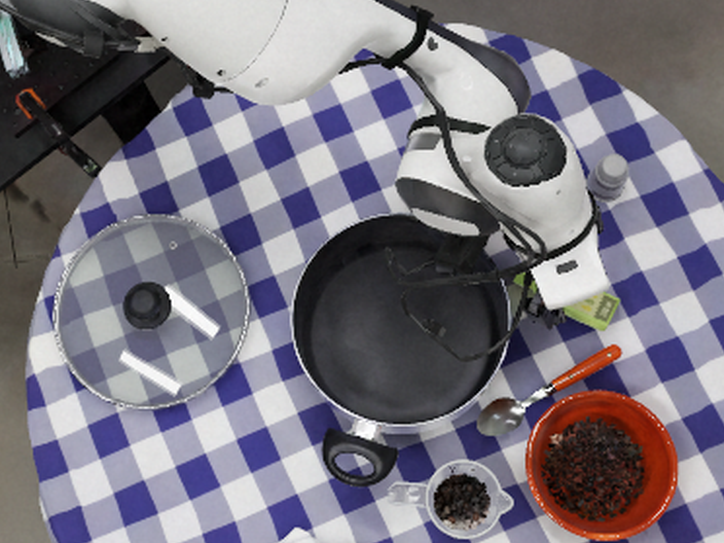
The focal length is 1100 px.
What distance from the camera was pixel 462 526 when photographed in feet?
4.087

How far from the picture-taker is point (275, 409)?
4.352ft

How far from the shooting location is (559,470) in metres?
1.285

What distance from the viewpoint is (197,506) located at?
1.300m

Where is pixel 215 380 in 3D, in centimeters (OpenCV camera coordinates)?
(-17.9, 13.2, 132.4)

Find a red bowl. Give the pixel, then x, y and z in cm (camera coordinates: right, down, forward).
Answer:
(631,522), at (29.6, 27.8, 124.5)

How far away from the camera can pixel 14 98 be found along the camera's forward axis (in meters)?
1.421

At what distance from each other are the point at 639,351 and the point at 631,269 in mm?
100

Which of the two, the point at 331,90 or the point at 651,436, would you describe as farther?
the point at 331,90

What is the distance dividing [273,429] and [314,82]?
1.713 feet

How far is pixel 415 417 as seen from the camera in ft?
4.315

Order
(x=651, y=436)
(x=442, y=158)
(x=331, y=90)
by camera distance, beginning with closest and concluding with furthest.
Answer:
(x=442, y=158) → (x=651, y=436) → (x=331, y=90)

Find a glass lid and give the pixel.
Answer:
(162, 296)

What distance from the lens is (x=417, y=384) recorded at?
1.325m

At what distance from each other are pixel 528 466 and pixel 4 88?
82.0 cm

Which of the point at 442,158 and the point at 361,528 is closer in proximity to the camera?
the point at 442,158

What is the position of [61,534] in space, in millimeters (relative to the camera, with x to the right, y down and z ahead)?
(-361, 316, 1294)

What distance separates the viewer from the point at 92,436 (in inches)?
52.17

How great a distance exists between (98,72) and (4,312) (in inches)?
33.62
